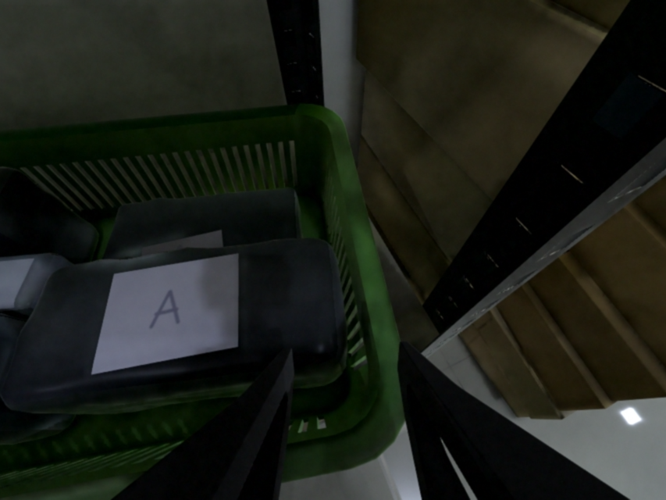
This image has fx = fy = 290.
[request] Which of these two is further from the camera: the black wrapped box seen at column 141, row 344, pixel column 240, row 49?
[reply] Pixel column 240, row 49.
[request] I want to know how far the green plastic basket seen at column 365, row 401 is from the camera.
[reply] 0.150 m.
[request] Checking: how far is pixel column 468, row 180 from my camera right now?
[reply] 0.237 m.
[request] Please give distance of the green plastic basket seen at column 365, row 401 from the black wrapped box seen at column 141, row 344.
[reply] 0.122 m.
